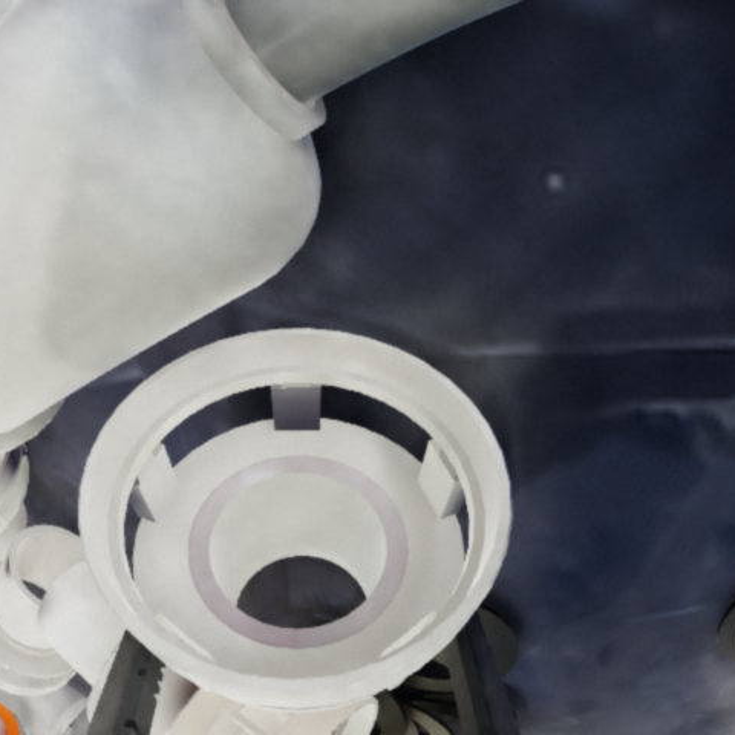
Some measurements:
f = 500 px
the spot at pixel (380, 461) along-axis offset from the fingertips: 1.7cm
the spot at pixel (380, 461) left or right of hand: Right
EE vertical move in image to aim at the spot at pixel (380, 461): Up
